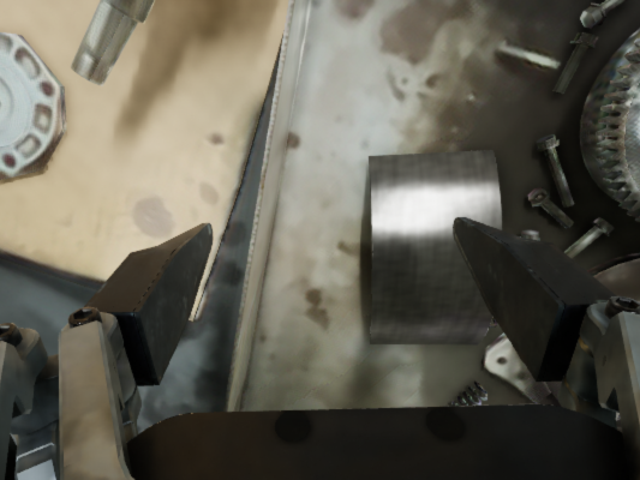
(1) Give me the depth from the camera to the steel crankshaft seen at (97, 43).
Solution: 6.3 in
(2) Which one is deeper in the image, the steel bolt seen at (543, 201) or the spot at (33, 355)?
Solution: the steel bolt seen at (543, 201)
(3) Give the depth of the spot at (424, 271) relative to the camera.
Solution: 8.0 in
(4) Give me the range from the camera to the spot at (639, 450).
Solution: 1.7 in
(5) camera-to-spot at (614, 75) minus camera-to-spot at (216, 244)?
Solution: -1.8 in
